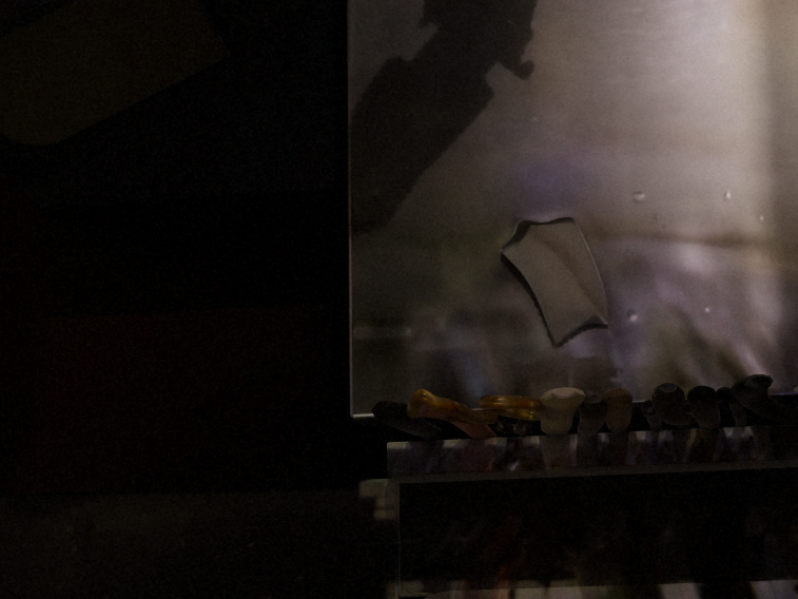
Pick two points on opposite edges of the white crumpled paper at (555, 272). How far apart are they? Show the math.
Actual size ≈ 10.3 cm
Edge pixels: (530, 220), (582, 326)
Size in the image = √((582 - 530)² + (326 - 220)²) = 118 px
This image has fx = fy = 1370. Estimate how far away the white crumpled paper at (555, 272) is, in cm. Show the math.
Distance from the camera = focal length × actual size / size in the image = 1370 × 10.3 / 118 = 119.6 cm
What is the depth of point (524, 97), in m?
1.197
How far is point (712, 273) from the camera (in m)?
1.155
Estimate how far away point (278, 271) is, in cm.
199.0
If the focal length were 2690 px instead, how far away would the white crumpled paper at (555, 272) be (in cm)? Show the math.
Distance from the camera = focal length × actual size / size in the image = 2690 × 10.3 / 118 = 234.8 cm
